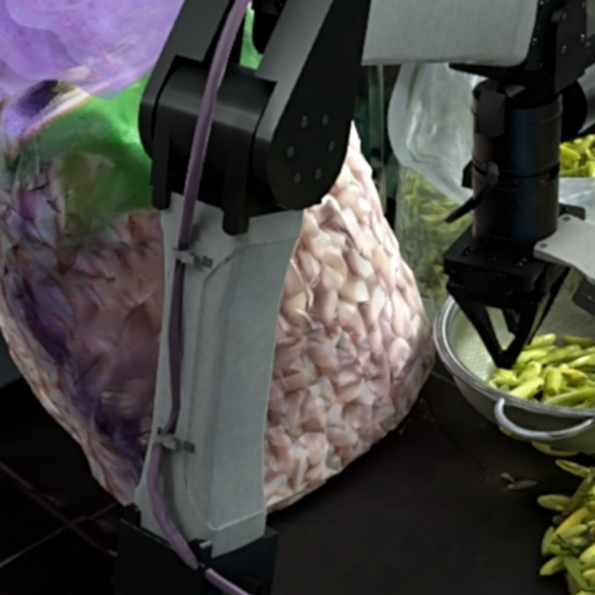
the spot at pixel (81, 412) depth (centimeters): 106.1
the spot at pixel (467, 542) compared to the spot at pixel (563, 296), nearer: spot at pixel (467, 542)
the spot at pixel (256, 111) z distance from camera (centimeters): 69.6
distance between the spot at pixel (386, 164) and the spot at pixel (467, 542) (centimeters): 55.3
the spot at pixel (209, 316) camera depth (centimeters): 74.1
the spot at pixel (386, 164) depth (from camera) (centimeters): 150.3
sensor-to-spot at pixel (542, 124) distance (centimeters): 91.7
